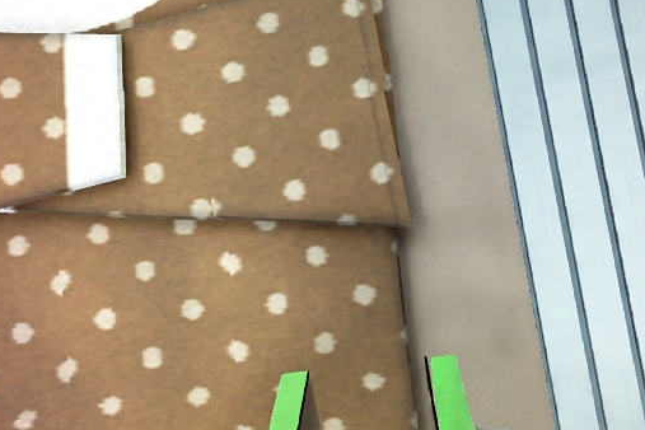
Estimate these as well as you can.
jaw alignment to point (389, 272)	1 centimetre right / 0 centimetres up.
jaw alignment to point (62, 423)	12 centimetres left / 6 centimetres down.
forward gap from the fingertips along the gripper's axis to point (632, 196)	22 centimetres.
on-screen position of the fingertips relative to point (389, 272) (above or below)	Below.
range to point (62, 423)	23 centimetres.
